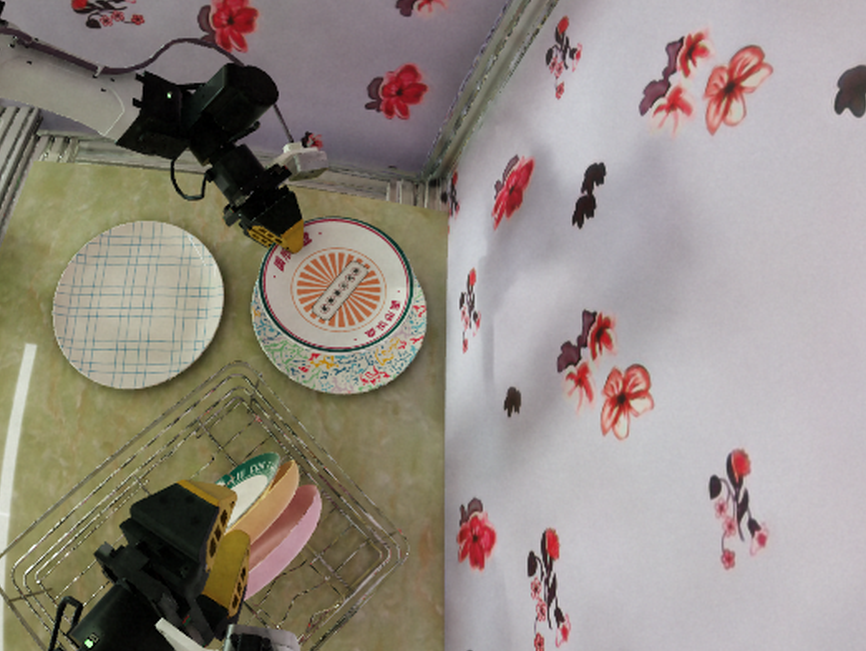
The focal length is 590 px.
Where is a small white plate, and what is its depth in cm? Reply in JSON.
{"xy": [311, 296], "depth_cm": 64.3}
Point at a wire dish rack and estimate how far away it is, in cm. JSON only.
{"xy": [340, 623], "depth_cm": 58.8}
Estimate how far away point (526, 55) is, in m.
0.691
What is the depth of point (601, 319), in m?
0.476
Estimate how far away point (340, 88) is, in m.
0.783
